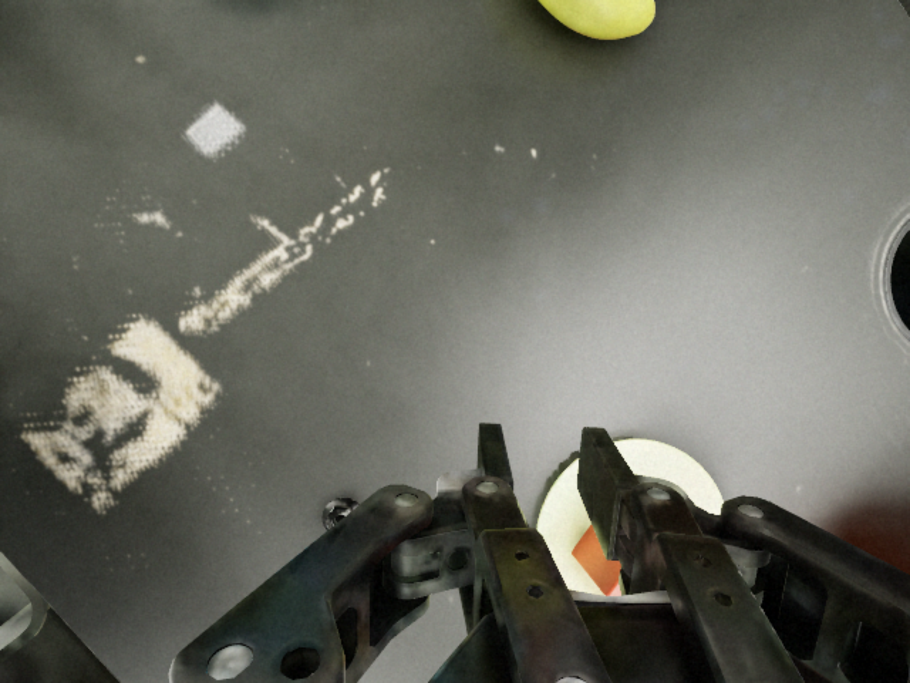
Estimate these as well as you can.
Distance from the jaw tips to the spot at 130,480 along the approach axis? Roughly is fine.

roughly 6cm

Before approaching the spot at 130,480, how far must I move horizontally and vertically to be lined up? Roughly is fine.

17cm left / 4cm down

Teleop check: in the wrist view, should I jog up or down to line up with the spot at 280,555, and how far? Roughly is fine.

8cm down

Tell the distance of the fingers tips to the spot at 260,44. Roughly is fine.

roughly 21cm

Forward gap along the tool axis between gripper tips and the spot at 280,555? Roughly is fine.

roughly 5cm

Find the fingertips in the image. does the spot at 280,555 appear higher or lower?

lower

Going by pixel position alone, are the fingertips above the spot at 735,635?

yes

